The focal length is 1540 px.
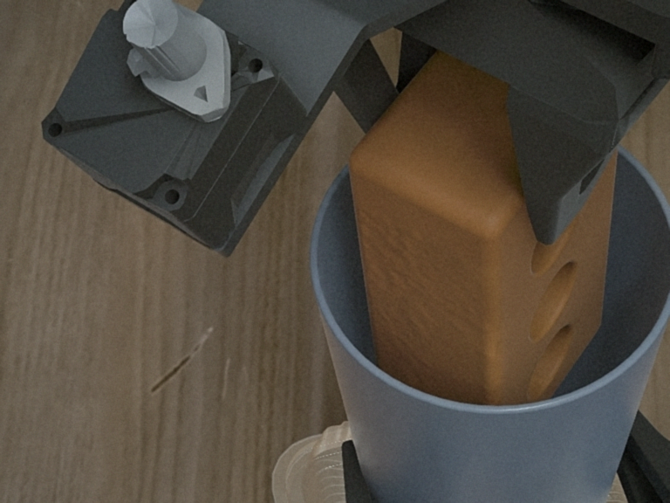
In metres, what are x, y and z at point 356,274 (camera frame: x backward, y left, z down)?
(-0.417, -0.006, 0.006)

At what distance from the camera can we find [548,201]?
30.0 centimetres

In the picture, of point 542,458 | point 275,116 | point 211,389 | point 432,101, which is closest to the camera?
point 275,116

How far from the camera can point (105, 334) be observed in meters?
0.656

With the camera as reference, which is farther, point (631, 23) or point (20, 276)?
point (20, 276)

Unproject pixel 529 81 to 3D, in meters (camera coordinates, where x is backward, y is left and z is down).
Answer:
(-0.257, -0.033, -0.028)

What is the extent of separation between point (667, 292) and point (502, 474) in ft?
0.198

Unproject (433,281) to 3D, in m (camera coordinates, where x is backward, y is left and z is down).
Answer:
(-0.336, -0.021, 0.007)

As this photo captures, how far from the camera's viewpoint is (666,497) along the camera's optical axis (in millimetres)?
431

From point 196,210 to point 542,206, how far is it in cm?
11.4

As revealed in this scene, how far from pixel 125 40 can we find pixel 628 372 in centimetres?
18.1

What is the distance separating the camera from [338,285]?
0.405 meters

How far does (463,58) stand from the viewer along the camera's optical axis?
0.861 feet

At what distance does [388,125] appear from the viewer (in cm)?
32.3

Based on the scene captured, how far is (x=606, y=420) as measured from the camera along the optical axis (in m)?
0.372

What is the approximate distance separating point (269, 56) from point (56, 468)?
1.393ft

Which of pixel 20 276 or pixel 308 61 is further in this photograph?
pixel 20 276

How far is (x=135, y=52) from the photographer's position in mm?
200

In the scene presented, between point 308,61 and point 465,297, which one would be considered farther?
point 465,297

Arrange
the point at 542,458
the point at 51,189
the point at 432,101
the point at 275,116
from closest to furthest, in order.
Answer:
1. the point at 275,116
2. the point at 432,101
3. the point at 542,458
4. the point at 51,189

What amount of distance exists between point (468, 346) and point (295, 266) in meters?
0.322

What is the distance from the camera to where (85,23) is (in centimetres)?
75.4

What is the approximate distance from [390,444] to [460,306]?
0.063m
